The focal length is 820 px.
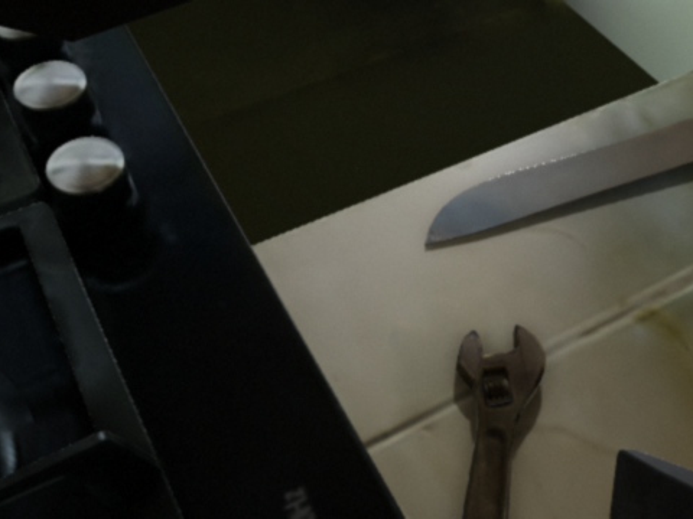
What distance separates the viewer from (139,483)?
0.329m

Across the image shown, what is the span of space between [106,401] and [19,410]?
1.68 inches

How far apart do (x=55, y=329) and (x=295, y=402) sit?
0.397ft

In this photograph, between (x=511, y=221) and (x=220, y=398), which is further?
(x=511, y=221)

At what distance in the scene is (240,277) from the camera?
0.404 m

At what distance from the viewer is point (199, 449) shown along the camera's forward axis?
1.151 feet

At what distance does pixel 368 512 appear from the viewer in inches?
13.16

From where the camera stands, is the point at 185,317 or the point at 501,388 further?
the point at 501,388

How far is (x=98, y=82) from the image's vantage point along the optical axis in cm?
48.7

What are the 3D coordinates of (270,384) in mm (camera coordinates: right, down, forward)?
(-34, 57, 369)

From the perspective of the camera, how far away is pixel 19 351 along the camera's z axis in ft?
1.245

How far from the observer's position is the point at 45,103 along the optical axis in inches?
16.95

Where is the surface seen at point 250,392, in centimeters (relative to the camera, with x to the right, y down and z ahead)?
(-4.3, 6.0, 36.7)

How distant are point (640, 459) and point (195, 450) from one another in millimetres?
261

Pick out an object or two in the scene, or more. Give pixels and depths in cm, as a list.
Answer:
- adjustable wrench (504, 415): 40.5 cm
- knife (458, 215): 49.3 cm

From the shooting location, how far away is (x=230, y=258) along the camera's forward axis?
41.0 centimetres

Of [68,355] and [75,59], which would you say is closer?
[68,355]

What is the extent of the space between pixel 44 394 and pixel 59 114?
0.154m
